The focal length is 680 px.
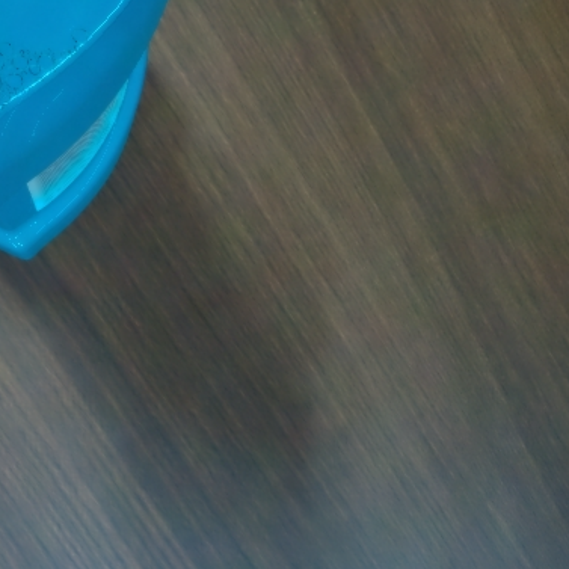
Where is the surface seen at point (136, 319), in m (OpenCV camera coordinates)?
(-0.045, 0.011, 0.212)

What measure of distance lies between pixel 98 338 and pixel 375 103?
121 mm

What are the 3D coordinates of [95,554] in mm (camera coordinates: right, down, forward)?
(-56, 81, 206)

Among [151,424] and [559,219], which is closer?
[151,424]

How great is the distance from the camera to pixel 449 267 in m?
0.24

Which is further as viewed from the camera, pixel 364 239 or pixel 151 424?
pixel 364 239

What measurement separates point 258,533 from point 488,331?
108 millimetres

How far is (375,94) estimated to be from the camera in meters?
0.24

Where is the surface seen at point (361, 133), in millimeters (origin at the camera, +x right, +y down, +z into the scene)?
(27, -52, 235)

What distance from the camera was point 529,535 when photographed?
0.25 meters

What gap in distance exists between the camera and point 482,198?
0.815 feet

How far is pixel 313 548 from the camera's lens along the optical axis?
22.5 centimetres

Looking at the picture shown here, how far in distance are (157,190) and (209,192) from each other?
1.6 cm

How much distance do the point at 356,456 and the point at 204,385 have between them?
0.191 ft

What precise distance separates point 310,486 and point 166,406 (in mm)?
55

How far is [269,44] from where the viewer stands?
22.7cm

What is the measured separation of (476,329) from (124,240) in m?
0.13

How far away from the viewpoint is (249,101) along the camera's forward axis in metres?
0.22

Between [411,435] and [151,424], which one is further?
[411,435]

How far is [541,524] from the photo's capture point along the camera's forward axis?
0.824 feet

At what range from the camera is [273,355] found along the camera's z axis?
22.4 cm

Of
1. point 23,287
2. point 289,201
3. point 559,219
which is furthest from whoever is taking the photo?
point 559,219

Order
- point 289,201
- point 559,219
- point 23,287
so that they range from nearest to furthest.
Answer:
point 23,287 → point 289,201 → point 559,219
